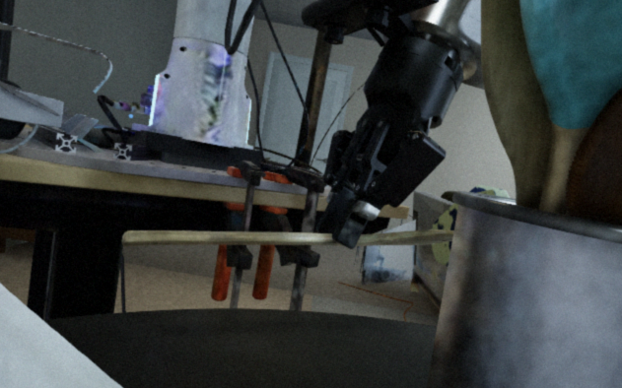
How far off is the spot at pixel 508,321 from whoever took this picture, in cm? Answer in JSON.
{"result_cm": 14.9}
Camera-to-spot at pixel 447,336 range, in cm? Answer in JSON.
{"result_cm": 18.2}
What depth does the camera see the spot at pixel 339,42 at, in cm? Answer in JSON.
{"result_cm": 37.4}
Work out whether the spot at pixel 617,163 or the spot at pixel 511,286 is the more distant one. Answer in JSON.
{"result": "spot at pixel 511,286"}
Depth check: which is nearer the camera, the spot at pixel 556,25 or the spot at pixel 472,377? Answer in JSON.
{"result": "spot at pixel 556,25"}
